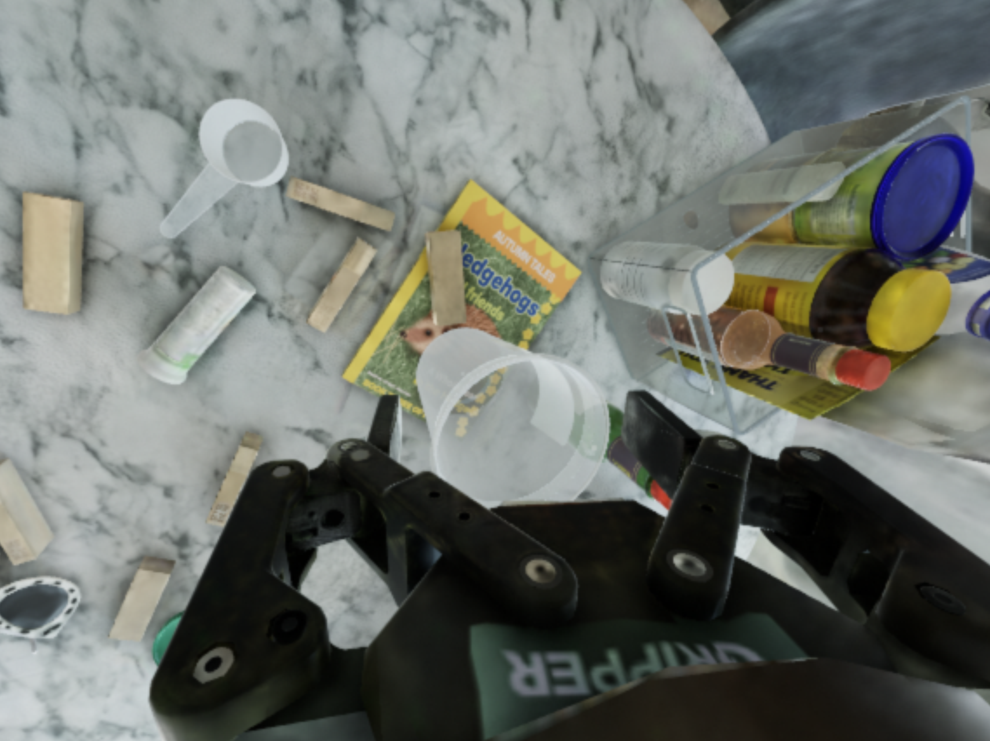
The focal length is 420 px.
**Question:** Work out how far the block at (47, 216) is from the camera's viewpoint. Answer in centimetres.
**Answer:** about 26.9 cm

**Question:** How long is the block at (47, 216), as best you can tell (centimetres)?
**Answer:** about 7.6 cm

